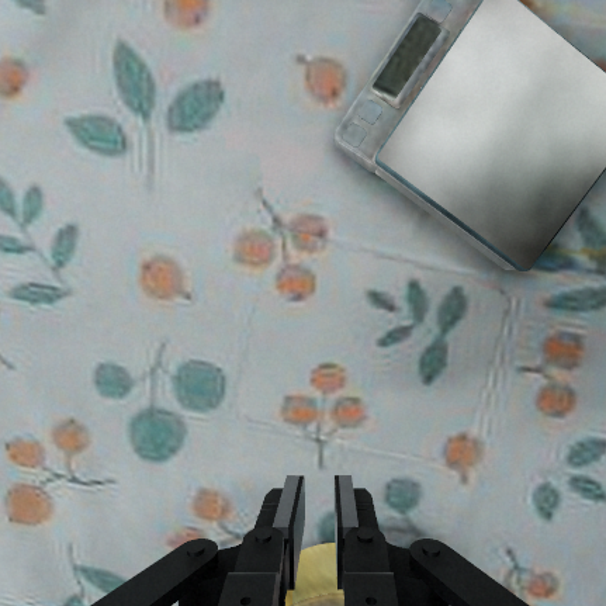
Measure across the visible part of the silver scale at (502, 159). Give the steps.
True size ≈ 12.2 cm
Edges: (390, 46), (588, 192)
Size in the image = √((588 - 390)² + (192 - 46)²) = 246 px
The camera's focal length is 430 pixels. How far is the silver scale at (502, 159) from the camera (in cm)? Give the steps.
Distance from the camera = focal length × true size / size in the image = 430 × 12.2 / 246 = 21.3 cm
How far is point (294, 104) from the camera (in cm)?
22.6
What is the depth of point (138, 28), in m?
0.220
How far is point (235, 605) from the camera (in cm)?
9.6
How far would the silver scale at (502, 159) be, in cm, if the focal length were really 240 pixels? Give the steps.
Distance from the camera = focal length × true size / size in the image = 240 × 12.2 / 246 = 11.9 cm
